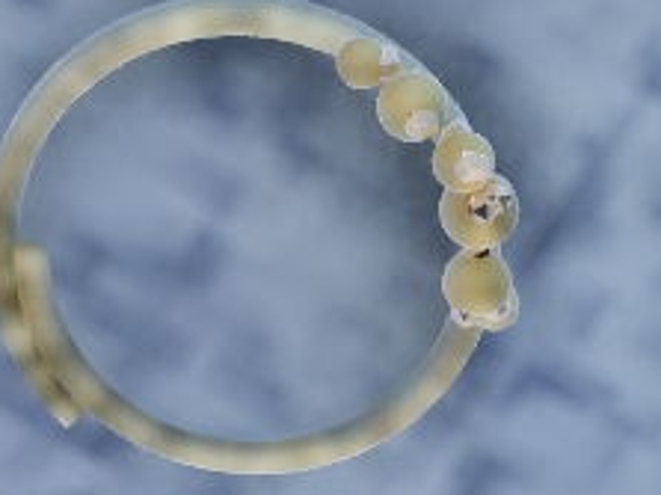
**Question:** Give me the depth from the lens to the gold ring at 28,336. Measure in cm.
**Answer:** 9.7 centimetres

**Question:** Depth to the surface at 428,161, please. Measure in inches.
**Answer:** 3.8 inches

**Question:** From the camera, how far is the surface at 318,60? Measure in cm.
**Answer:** 9.4 centimetres

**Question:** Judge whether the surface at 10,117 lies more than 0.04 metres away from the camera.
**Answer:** yes

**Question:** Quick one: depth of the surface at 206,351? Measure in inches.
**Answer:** 3.9 inches

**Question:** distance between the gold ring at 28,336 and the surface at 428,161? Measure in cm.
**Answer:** 1.9 centimetres

